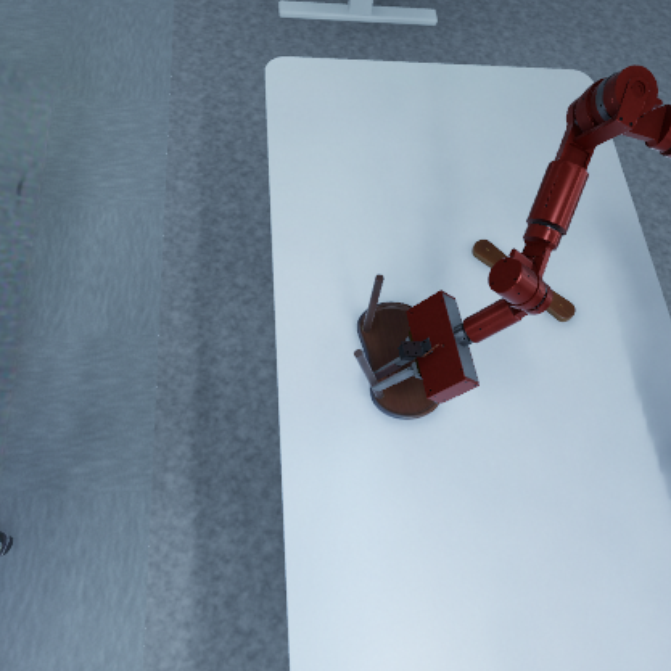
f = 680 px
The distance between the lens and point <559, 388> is 1.3 meters.
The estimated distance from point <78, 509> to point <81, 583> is 0.2 meters.
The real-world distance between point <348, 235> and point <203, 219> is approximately 1.1 meters.
